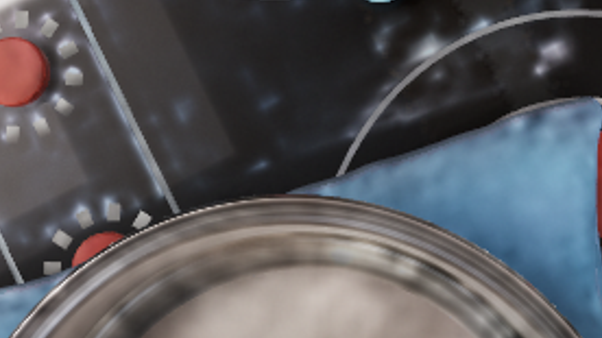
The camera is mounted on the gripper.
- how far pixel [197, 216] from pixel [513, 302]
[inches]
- roughly 1.7 in
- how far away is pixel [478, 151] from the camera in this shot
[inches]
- roughly 6.9 in
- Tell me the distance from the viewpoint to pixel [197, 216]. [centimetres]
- roughly 15.1 cm
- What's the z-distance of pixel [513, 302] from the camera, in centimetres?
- roughly 14.9 cm
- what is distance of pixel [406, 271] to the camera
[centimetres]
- roughly 17.6 cm
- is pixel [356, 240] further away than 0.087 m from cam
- yes
